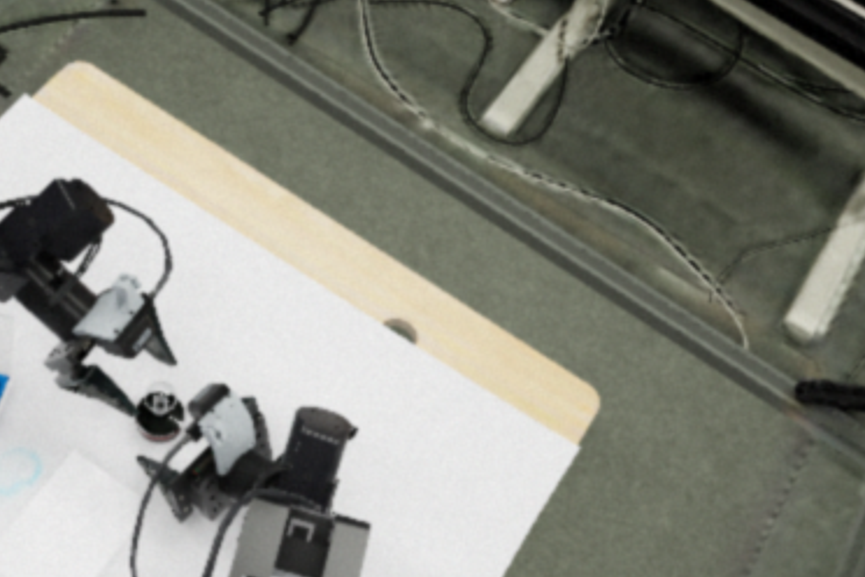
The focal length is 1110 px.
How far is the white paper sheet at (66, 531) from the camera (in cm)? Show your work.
Actual size ≈ 10.2 cm
Endpoints: (30, 504), (106, 563)
Size in the image = sqrt((106 - 30)^2 + (563 - 504)^2) = 96 px
Distance from the camera = focal length * actual size / size in the image = 1110 * 10.2 / 96 = 117.9 cm
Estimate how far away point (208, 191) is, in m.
1.374
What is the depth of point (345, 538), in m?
0.797
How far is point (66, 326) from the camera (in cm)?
107.5
